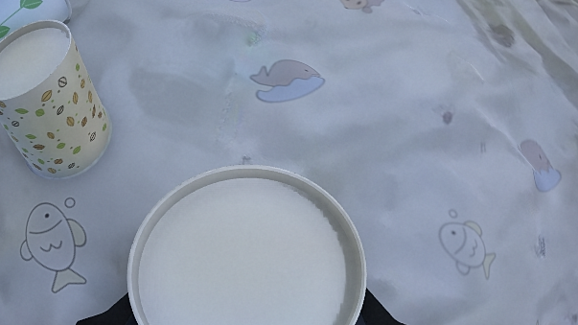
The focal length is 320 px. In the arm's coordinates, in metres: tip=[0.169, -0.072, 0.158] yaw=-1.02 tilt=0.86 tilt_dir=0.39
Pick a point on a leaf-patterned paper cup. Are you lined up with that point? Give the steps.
Leaf-patterned paper cup: pixel (49, 139)
Spot straight below the gripper: (235, 290)
Gap right in the picture ≈ -0.102 m
Gap up in the picture ≈ 0.058 m
Picture right, in the arm's axes = (cos(yaw), sin(yaw)) = (cos(-1.02), sin(-1.02)) = (0.523, -0.852)
Picture up, in the arm's axes = (-sin(yaw), cos(yaw)) = (0.852, 0.523)
Move = gap right × picture right + gap up × picture up = -0.102 × (0.523, -0.852) + 0.058 × (0.852, 0.523) = (-0.004, 0.117) m
Goal = tip + move = (0.169, -0.072) + (-0.004, 0.117) = (0.165, 0.045) m
Length of the move = √((-0.004)² + 0.117²) = 0.117 m
Lined up (within 0.02 m)? 0.117 ≥ 0.02, so no
